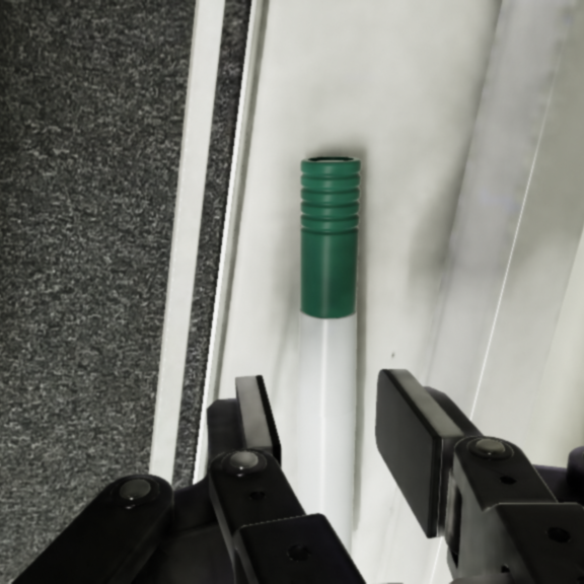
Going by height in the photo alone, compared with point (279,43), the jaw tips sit lower.
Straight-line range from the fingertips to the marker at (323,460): 3.7 centimetres.
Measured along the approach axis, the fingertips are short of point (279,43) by 3.2 centimetres.
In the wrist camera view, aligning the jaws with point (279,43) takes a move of 0.6 centimetres to the left and 8.8 centimetres up.
